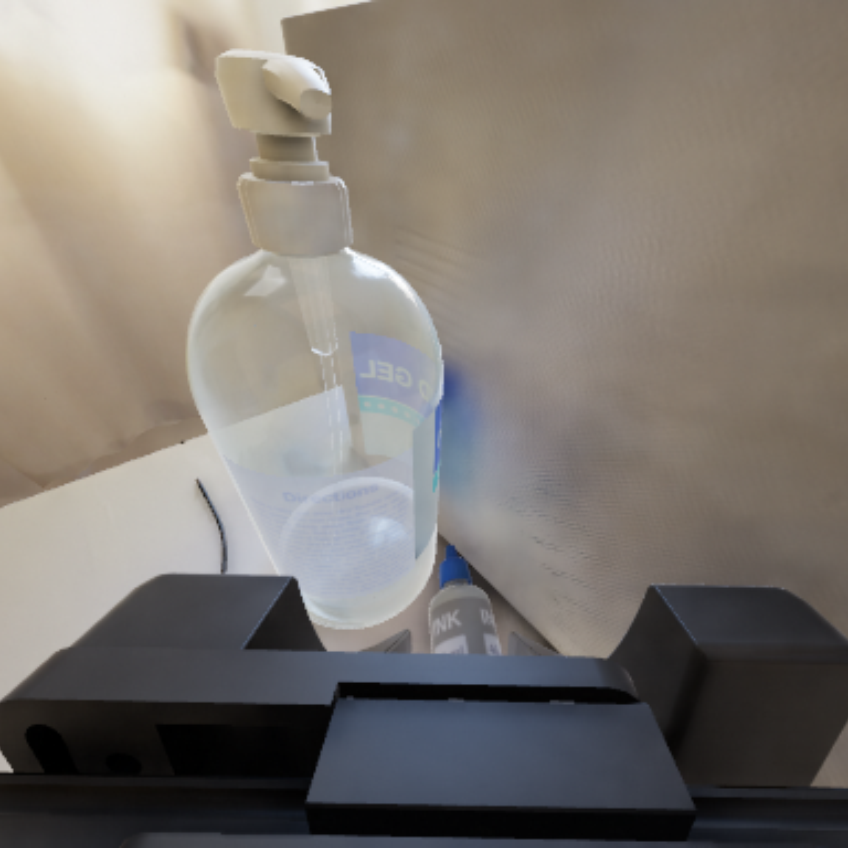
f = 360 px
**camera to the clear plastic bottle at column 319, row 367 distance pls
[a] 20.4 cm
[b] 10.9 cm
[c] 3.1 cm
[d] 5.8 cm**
b

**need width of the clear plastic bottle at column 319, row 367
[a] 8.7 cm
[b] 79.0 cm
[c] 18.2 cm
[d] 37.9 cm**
a

